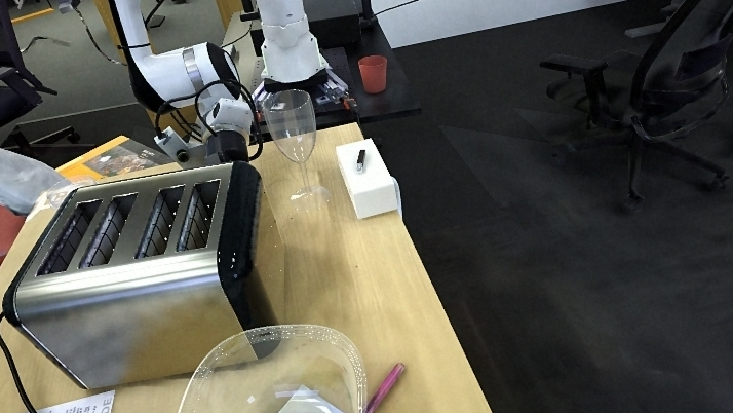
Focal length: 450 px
How far does the plastic bag at (x=12, y=173) lie from the point of view of this shot, in mm? Return JSON.

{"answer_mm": 1072}

How far does the clear plastic container at (x=246, y=400) lie from the point of view of this shot, in mm? Return JSON.

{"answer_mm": 525}

How far does the wine glass at (x=285, y=121) lie from the point of view of this shot, in mm? Return JSON.

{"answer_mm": 717}

How far does pixel (x=715, y=285) lie from the point of view of this shot, in mm? Return JSON.

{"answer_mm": 1482}

